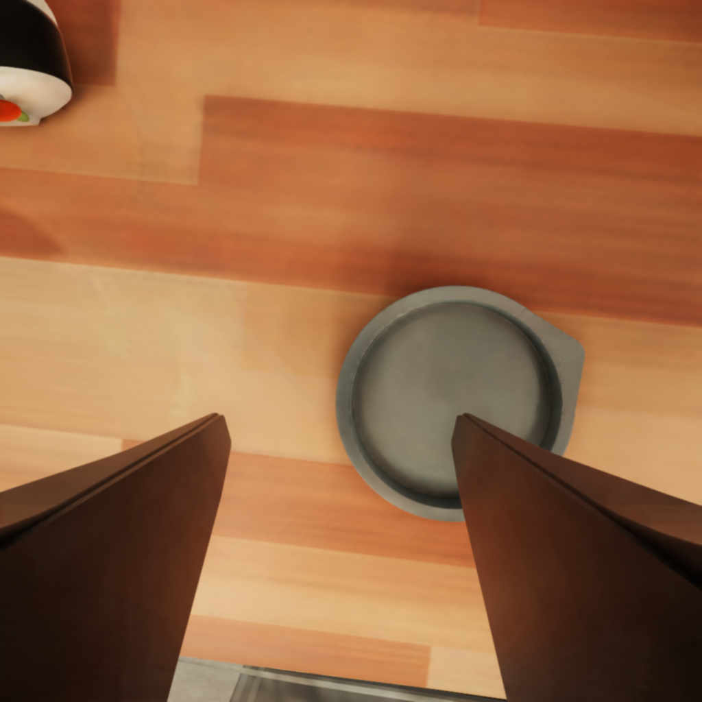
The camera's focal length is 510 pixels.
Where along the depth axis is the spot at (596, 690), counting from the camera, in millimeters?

56 mm

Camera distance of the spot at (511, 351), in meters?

0.15 m

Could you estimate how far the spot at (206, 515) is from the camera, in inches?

4 in

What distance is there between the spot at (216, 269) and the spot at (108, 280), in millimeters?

38 mm

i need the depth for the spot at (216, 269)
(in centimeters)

17 cm

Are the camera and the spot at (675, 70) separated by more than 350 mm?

no

